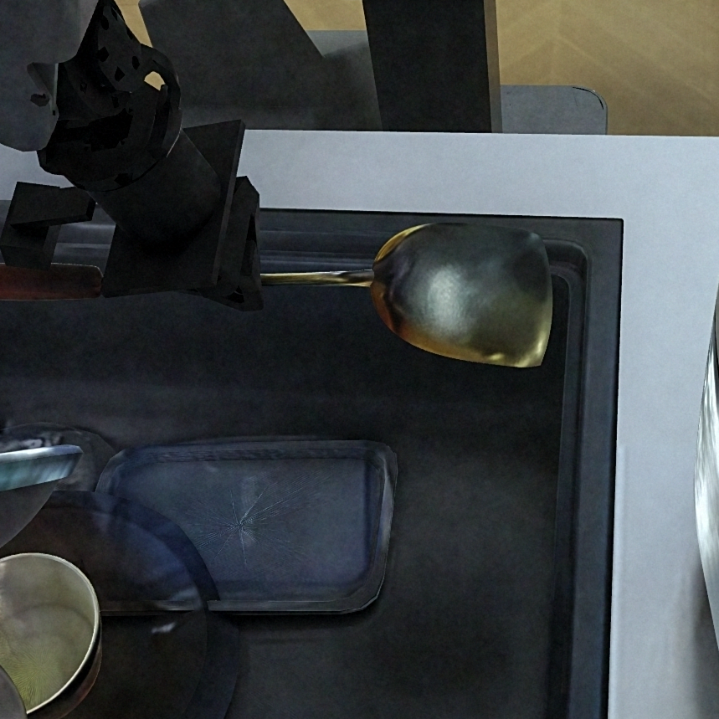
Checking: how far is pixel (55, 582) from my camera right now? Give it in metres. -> Seen from the camera, pixel (55, 582) lies at a depth of 0.853 m.
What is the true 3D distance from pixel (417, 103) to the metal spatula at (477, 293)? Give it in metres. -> The distance from pixel (417, 103) to the metal spatula at (477, 293) is 0.667 m.
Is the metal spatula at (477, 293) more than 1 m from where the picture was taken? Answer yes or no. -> no
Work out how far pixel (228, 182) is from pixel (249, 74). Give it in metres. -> Pixel (228, 182) and pixel (249, 74) are 0.731 m apart.
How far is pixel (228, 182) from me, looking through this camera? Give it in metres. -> The range from the camera to pixel (228, 182) is 0.645 m.
